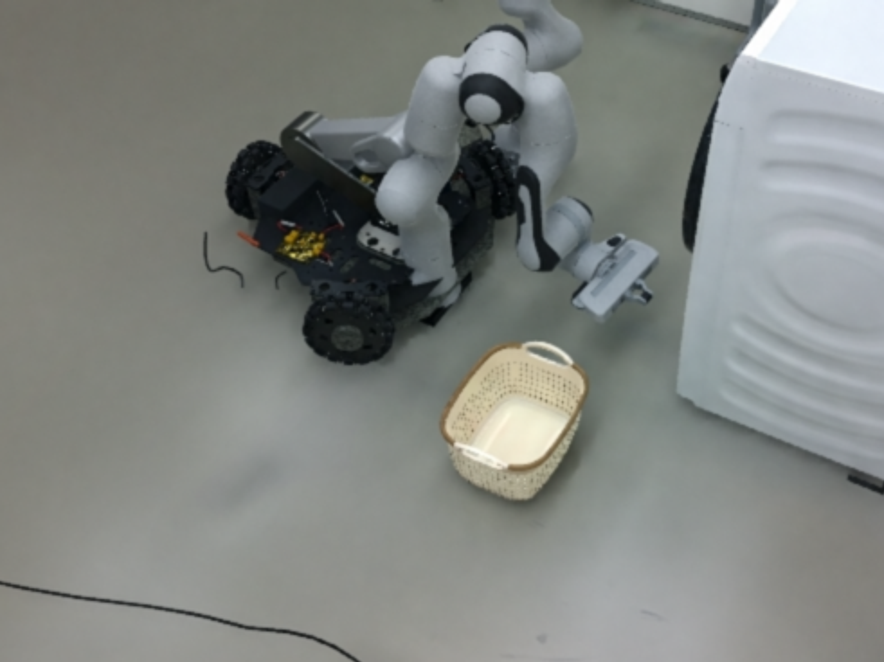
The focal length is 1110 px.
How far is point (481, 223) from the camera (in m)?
2.563
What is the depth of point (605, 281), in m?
2.317
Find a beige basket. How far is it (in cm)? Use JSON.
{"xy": [510, 456], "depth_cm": 223.8}
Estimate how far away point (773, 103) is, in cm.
171.0
